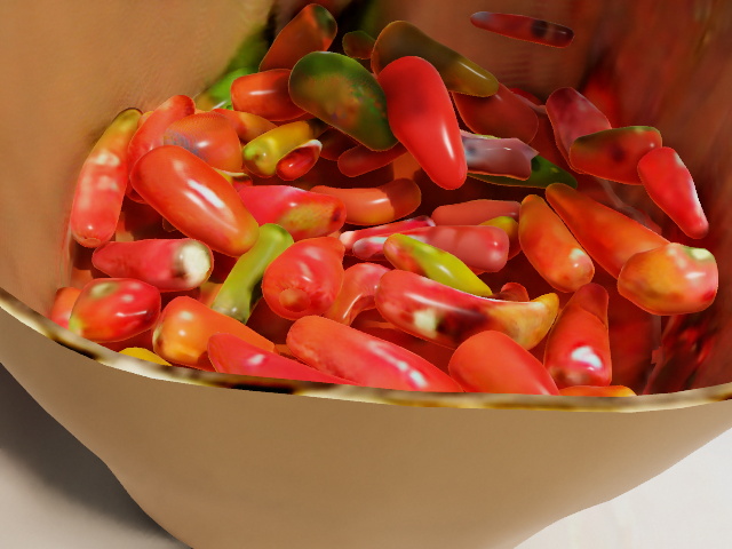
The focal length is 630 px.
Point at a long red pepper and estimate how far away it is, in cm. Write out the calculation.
Pixel: (412, 124)
Edge pixels: (393, 133), (454, 115)
Size in the image = √((454 − 393)² + (133 − 115)²) = 64 px
Actual size ≈ 3.7 cm
Distance = focal length × actual size / size in the image = 630 × 3.7 / 64 = 36.4 cm
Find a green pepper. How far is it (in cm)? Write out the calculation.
Pixel: (339, 84)
Edge pixels: (332, 126), (366, 69)
Size in the image = √((366 − 332)² + (126 − 69)²) = 66 px
Actual size ≈ 3.9 cm
Distance = focal length × actual size / size in the image = 630 × 3.9 / 66 = 37.2 cm
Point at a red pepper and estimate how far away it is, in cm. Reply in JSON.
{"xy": [89, 224], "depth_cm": 32.7}
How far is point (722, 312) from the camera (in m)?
0.307
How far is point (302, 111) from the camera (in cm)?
43.8
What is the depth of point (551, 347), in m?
0.310
